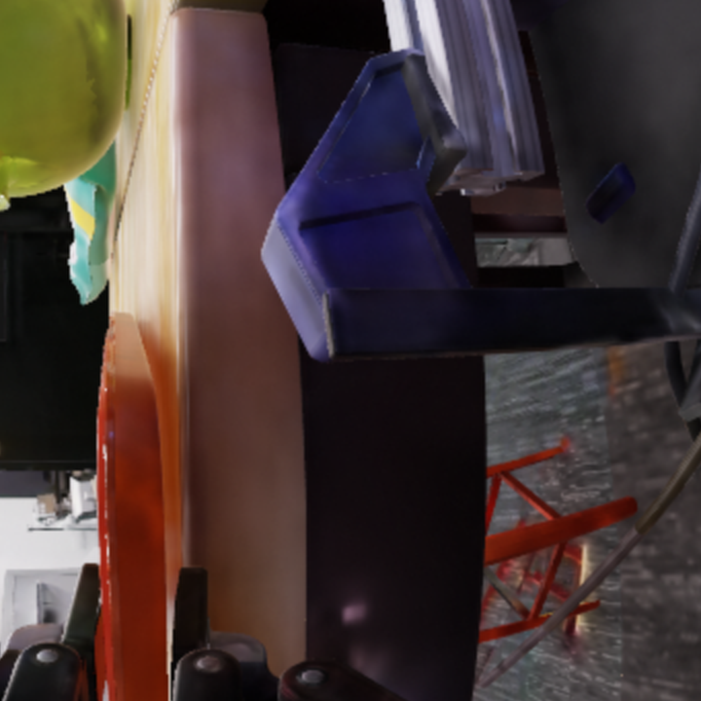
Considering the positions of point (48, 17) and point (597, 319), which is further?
point (48, 17)

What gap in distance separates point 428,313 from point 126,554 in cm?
7.2

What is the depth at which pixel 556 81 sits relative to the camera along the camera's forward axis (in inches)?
6.74

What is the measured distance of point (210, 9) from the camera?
0.18 meters

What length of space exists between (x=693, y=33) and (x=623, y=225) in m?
0.05

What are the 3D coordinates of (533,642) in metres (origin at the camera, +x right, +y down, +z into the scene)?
(0.039, 0.059, 0.115)

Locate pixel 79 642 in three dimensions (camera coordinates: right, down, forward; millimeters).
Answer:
(-49, 60, 108)

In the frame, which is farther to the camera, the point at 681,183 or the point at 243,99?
the point at 243,99

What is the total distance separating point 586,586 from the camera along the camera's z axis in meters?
0.10

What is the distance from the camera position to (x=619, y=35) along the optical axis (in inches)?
5.67

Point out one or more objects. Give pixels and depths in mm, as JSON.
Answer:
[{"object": "green bowl", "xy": [27, 46], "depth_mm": 263}, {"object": "red plastic lid", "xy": [134, 584], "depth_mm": 112}]

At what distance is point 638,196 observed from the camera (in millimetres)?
150

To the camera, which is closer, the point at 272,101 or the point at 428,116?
the point at 428,116

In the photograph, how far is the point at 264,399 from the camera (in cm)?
18.4

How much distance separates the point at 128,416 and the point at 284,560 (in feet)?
0.28

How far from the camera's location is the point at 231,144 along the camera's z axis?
0.18 metres

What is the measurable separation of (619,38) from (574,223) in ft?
0.18

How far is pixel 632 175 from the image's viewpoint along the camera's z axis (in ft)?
0.49
